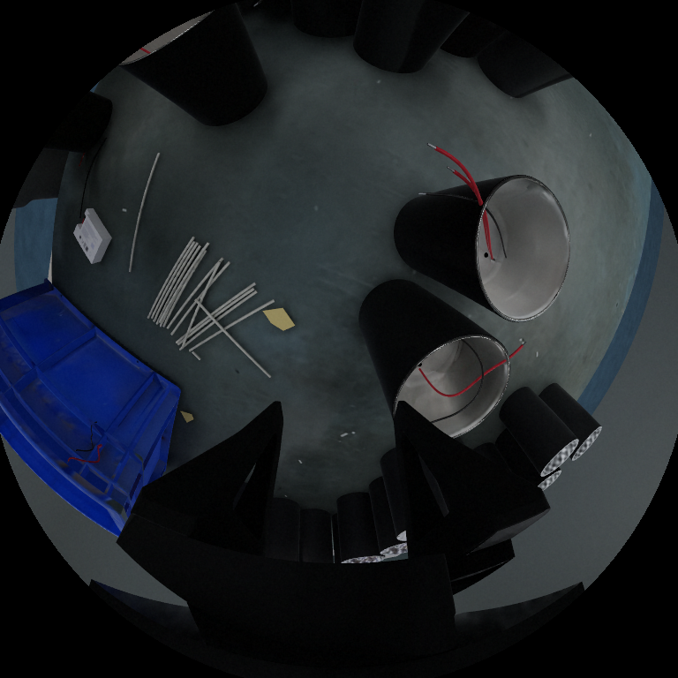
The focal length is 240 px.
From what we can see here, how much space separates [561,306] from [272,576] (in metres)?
0.50

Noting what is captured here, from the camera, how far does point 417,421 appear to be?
0.08 m

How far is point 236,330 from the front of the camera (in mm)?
284

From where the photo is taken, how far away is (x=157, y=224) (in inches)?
8.49

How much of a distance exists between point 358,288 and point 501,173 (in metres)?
0.25

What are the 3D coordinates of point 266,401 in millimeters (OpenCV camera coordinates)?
(-106, 90, 334)

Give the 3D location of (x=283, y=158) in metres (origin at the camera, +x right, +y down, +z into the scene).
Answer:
(-0.059, -0.192, 0.204)

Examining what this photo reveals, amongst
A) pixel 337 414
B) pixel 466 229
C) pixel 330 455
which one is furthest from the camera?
pixel 330 455

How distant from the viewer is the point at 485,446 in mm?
422

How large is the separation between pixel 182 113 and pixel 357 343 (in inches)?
14.95

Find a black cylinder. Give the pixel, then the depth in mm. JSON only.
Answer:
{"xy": [523, 418], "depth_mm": 324}

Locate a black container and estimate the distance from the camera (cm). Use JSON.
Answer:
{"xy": [424, 355], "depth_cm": 13.4}

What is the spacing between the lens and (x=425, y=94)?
169mm

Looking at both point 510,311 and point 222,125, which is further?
point 222,125

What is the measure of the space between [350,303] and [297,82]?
0.28 m

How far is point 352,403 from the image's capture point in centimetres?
34.5

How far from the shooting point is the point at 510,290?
0.535 ft

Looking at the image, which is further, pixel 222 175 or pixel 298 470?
pixel 298 470

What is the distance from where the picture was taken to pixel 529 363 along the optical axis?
0.35 m
